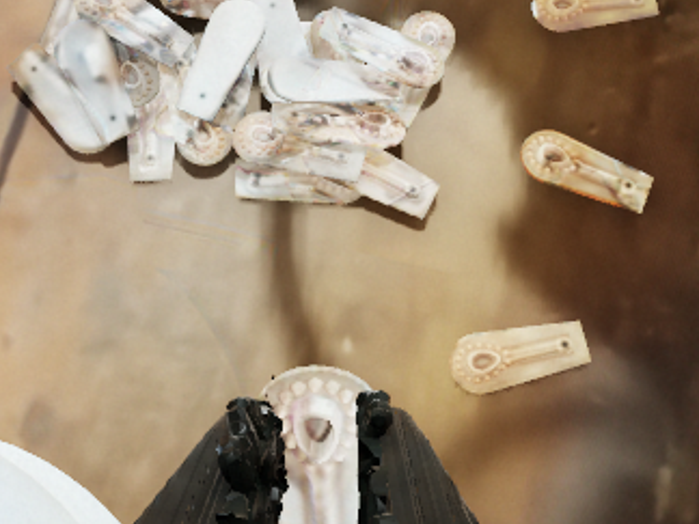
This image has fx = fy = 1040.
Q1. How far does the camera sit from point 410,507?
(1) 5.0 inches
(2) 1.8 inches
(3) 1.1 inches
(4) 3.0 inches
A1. (4) 3.0 inches

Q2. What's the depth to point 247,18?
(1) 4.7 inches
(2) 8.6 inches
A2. (2) 8.6 inches

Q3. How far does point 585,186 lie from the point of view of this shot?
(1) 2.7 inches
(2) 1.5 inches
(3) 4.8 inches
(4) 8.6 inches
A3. (4) 8.6 inches

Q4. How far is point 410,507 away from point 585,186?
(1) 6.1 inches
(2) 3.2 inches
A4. (1) 6.1 inches

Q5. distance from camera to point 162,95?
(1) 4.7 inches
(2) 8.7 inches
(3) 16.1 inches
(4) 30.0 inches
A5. (2) 8.7 inches

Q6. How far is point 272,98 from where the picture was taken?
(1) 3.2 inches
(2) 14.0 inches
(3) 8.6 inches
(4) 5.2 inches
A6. (3) 8.6 inches

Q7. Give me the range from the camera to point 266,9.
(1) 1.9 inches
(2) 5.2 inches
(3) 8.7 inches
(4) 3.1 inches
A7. (3) 8.7 inches

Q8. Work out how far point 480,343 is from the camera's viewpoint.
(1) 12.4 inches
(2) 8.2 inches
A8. (2) 8.2 inches

